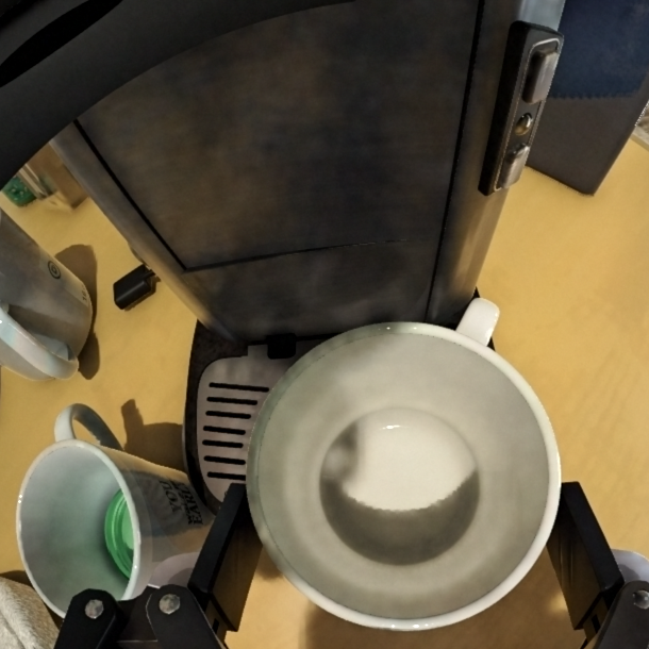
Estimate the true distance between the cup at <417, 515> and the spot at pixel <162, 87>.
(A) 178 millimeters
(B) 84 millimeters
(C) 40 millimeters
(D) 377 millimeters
A
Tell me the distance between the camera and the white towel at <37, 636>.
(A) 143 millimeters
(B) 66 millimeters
A
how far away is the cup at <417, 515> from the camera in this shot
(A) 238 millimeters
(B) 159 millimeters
B
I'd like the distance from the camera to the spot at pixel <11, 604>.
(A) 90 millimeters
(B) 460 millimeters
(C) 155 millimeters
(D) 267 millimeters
C
